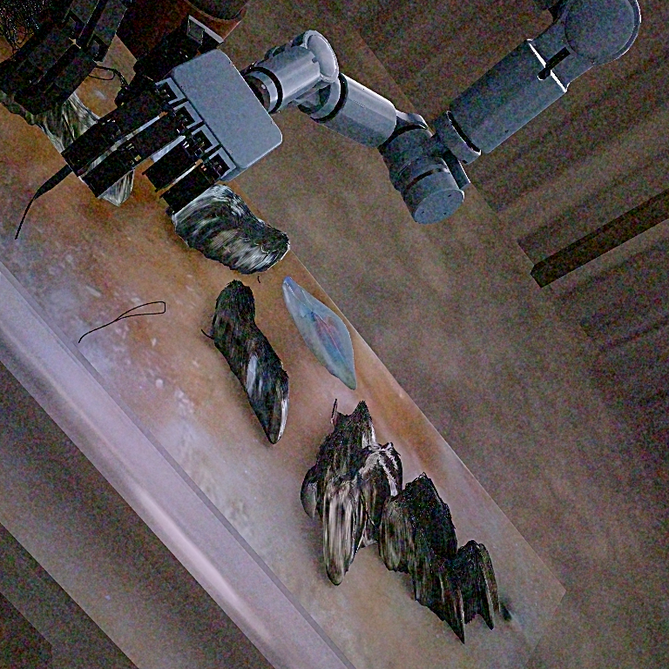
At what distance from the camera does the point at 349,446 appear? 1.02 m.
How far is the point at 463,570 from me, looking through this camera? 1.09 m.
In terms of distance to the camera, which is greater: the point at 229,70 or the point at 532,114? The point at 532,114.
